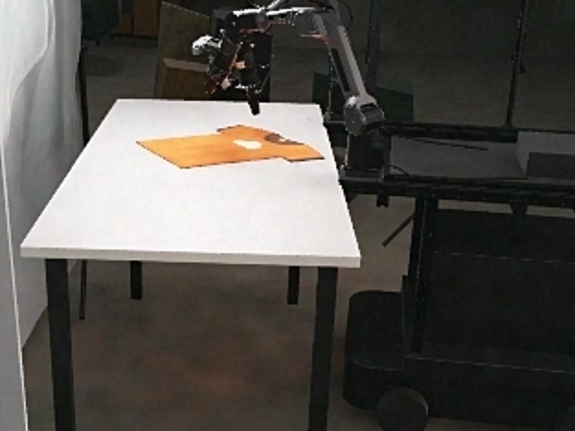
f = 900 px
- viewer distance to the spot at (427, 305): 8.4 ft
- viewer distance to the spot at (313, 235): 6.4 ft
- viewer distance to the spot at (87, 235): 6.2 ft
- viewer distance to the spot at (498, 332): 8.4 ft
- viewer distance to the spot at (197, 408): 8.7 ft
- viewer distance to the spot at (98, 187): 7.3 ft
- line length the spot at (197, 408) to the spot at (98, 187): 2.6 ft
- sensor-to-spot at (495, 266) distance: 8.2 ft
